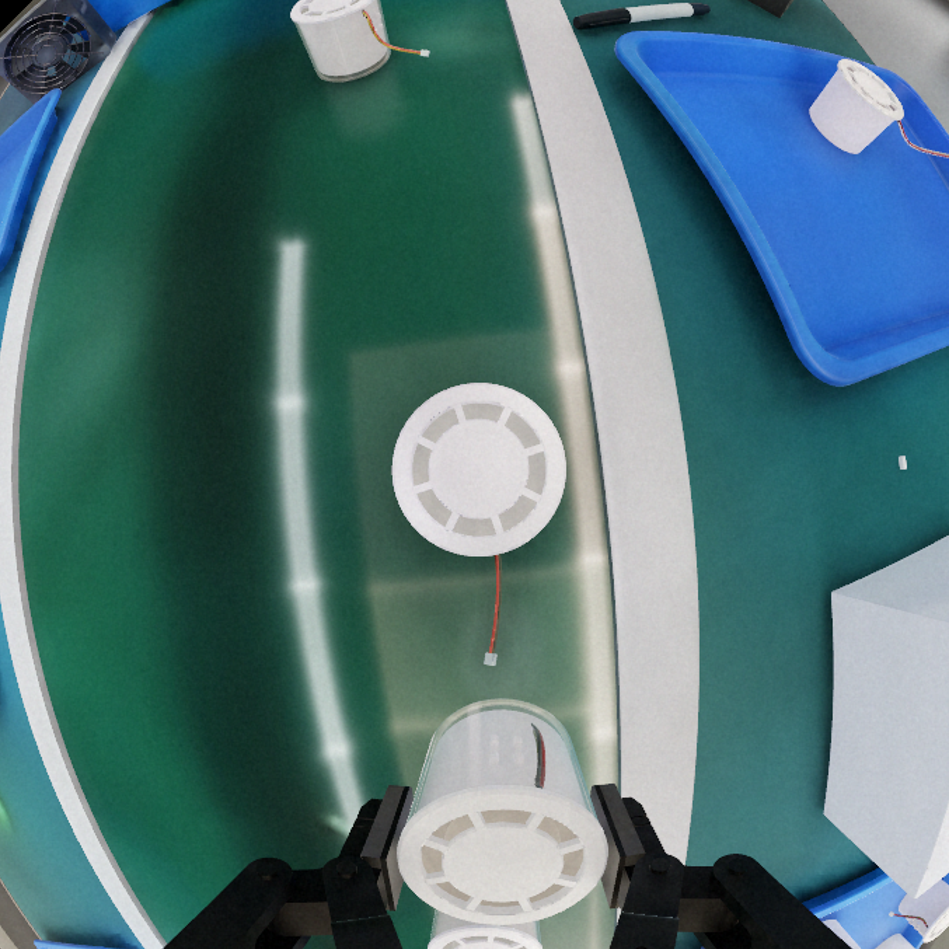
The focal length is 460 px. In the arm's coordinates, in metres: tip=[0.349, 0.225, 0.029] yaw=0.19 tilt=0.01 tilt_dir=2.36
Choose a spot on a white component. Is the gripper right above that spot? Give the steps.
White component: at (470, 460)
Going straight down, the gripper lands at: (501, 768)
Gap right in the image ≈ -0.009 m
Gap up in the image ≈ 0.111 m
Image right, in the arm's axes = (cos(yaw), sin(yaw)) = (cos(0.19), sin(0.19)) = (0.982, 0.189)
Image up, in the arm's axes = (-sin(yaw), cos(yaw)) = (-0.189, 0.982)
Move = gap right * image right + gap up * image up = -0.009 * (0.982, 0.189) + 0.111 * (-0.189, 0.982) = (-0.030, 0.107) m
New position = tip + move = (0.349, 0.225) + (-0.030, 0.107) = (0.319, 0.332) m
Length of the move = sqrt((-0.030)^2 + 0.107^2) = 0.111 m
Lined up (within 0.02 m)? 0.111 >= 0.02, so no
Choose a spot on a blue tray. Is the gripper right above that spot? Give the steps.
Blue tray: at (859, 237)
Going straight down, the gripper lands at: (501, 768)
Gap right in the image ≈ 0.232 m
Gap up in the image ≈ 0.264 m
Image right, in the arm's axes = (cos(yaw), sin(yaw)) = (cos(0.19), sin(0.19)) = (0.982, 0.189)
Image up, in the arm's axes = (-sin(yaw), cos(yaw)) = (-0.189, 0.982)
Move = gap right * image right + gap up * image up = 0.232 * (0.982, 0.189) + 0.264 * (-0.189, 0.982) = (0.178, 0.303) m
New position = tip + move = (0.349, 0.225) + (0.178, 0.303) = (0.527, 0.528) m
Length of the move = sqrt(0.178^2 + 0.303^2) = 0.351 m
Lined up (within 0.02 m)? 0.351 >= 0.02, so no
